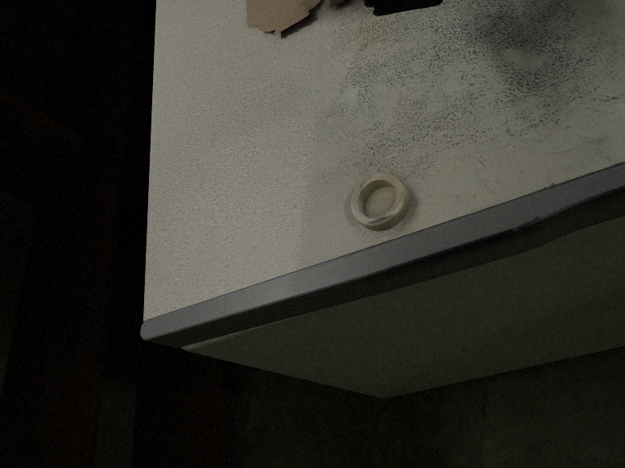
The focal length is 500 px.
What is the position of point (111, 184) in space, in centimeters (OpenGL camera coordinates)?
(-54.3, 13.5, -134.1)

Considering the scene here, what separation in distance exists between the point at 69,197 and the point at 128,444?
2.547ft

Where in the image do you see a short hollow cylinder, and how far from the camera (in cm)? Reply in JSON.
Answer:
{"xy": [388, 192], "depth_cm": 55.1}

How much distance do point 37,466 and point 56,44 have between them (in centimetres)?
140.4

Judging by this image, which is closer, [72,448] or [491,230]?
[491,230]

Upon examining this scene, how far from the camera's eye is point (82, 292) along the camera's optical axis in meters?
1.231

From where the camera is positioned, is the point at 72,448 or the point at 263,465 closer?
the point at 72,448

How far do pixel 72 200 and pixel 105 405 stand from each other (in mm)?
625

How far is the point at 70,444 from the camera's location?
3.481ft

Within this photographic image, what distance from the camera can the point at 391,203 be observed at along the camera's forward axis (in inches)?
21.40

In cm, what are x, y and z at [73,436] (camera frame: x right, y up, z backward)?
(-51.1, -43.4, -106.5)

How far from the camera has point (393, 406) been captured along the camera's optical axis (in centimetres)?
132.1

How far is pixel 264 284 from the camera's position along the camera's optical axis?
1.949ft

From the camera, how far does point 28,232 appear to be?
57.36 inches

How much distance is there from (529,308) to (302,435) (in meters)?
0.904

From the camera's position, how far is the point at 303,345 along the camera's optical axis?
0.761m

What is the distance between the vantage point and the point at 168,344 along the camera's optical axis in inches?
27.25

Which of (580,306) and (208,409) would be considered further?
(208,409)
